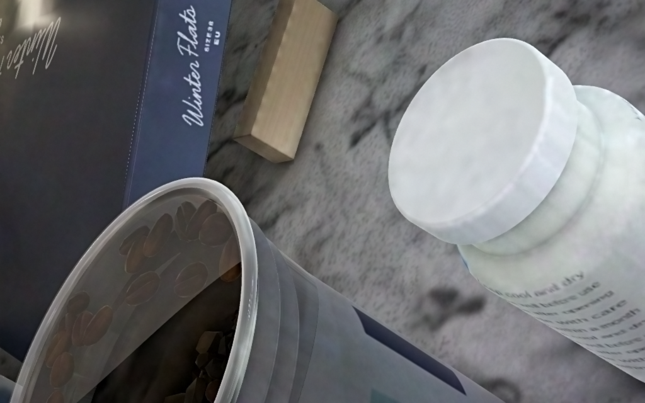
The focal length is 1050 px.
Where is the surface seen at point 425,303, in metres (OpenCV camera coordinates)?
(0.036, 0.035, 0.365)

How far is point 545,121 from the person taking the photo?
0.702 feet

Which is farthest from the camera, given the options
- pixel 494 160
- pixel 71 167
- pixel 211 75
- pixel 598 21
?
pixel 71 167

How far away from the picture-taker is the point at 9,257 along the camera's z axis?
0.504 meters

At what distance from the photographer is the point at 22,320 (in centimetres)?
48.0

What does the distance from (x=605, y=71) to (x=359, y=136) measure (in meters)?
0.121

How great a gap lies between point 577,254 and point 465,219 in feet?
0.090

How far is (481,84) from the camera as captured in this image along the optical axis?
0.234 metres

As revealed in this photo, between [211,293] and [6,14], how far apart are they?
1.075ft

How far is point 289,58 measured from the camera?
0.471 m

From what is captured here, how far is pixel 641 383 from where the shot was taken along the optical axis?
0.938ft

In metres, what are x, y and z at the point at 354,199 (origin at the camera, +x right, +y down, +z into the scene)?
(0.013, -0.001, 0.422)

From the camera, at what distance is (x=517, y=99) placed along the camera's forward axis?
223 mm

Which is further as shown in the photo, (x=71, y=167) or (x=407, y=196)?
(x=71, y=167)

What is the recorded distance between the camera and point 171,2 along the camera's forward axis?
41.1cm

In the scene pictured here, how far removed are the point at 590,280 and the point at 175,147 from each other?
0.735 feet

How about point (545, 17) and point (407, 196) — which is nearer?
point (407, 196)

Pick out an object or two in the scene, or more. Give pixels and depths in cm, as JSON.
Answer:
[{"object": "wooden block", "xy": [293, 21], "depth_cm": 47.5}]
